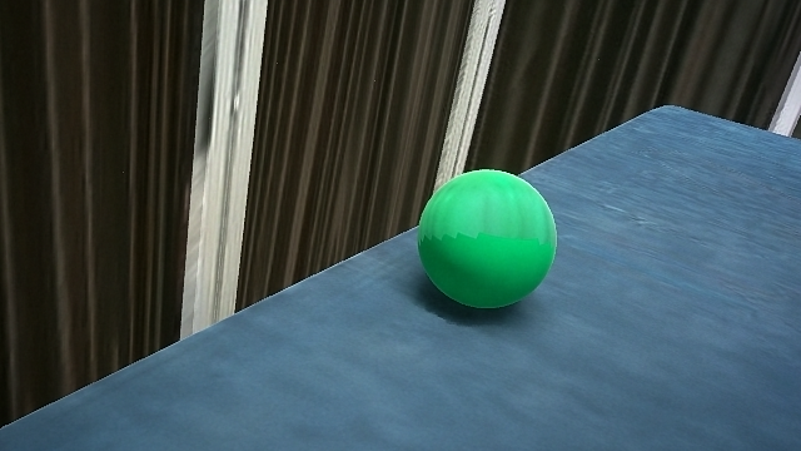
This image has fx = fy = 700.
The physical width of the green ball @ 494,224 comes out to 6.1 cm.
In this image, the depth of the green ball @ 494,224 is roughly 29.2 cm.
